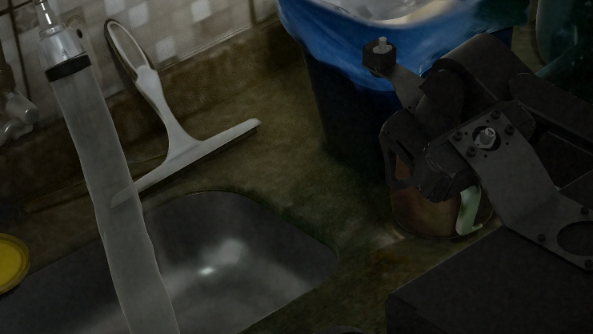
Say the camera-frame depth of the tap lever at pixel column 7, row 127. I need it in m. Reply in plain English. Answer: The camera is separated from the tap lever at pixel column 7, row 127 by 1.98 meters.
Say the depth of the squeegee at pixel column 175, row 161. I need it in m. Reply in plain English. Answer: The camera is separated from the squeegee at pixel column 175, row 161 by 2.12 meters.
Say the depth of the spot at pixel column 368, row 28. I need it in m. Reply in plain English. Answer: The camera is separated from the spot at pixel column 368, row 28 by 1.94 meters.
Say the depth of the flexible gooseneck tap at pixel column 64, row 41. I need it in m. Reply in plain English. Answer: The camera is separated from the flexible gooseneck tap at pixel column 64, row 41 by 1.82 meters.
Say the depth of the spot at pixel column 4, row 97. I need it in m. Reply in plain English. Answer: The camera is separated from the spot at pixel column 4, row 97 by 2.01 meters.
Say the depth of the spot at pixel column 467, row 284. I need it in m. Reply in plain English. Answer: The camera is separated from the spot at pixel column 467, row 284 by 1.20 meters.
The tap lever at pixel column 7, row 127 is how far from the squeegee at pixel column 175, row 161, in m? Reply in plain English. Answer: A string stretched from the squeegee at pixel column 175, row 161 to the tap lever at pixel column 7, row 127 would measure 0.23 meters.
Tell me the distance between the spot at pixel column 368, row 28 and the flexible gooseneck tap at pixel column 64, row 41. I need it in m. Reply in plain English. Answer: The real-world distance between the spot at pixel column 368, row 28 and the flexible gooseneck tap at pixel column 64, row 41 is approximately 0.33 meters.
